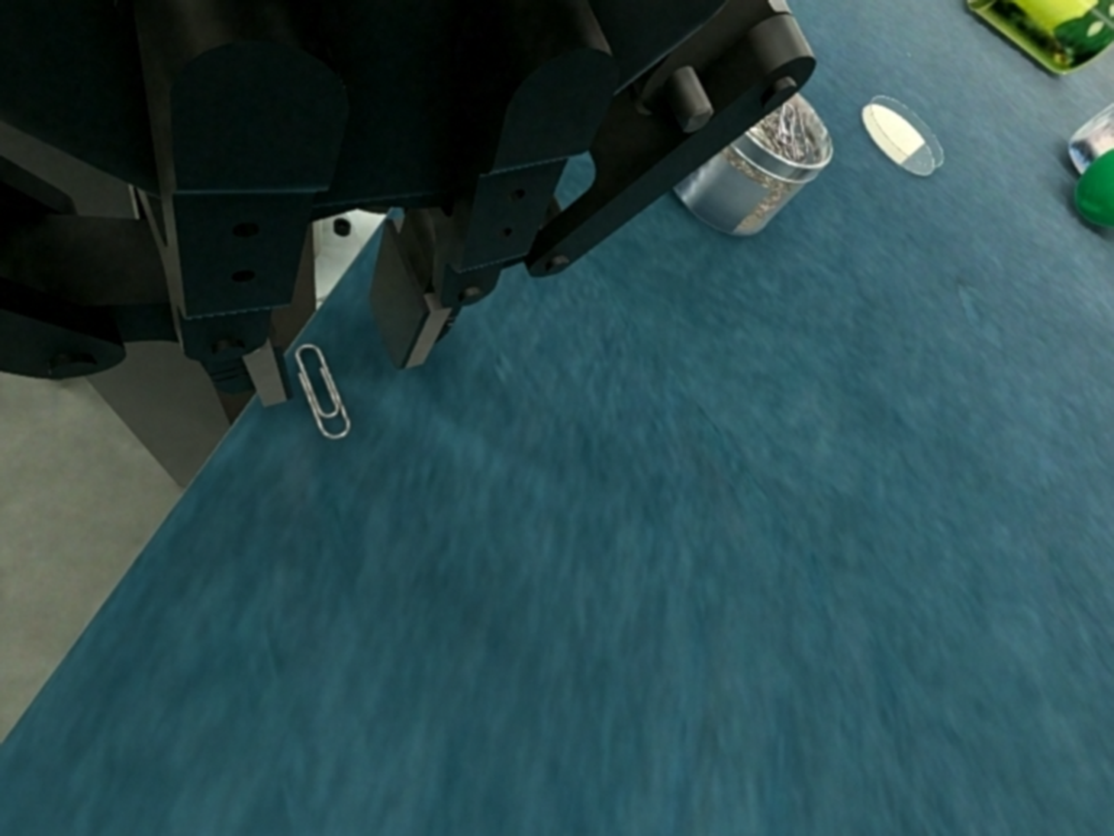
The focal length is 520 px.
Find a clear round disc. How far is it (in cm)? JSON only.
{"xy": [891, 119], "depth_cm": 35.7}
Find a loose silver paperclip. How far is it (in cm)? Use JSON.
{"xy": [324, 373], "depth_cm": 14.3}
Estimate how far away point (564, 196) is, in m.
0.209
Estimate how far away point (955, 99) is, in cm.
42.5
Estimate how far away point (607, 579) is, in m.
0.151
